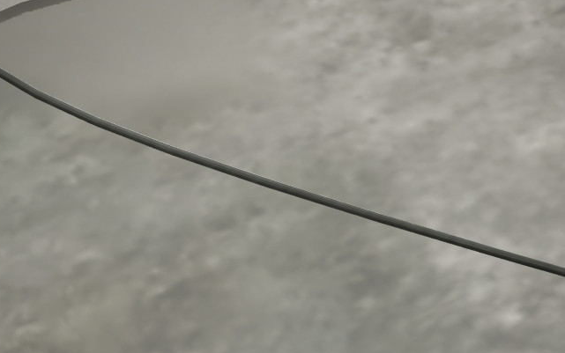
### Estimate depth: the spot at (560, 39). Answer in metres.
2.28

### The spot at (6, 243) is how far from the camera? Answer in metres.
2.05

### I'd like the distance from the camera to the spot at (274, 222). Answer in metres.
2.06

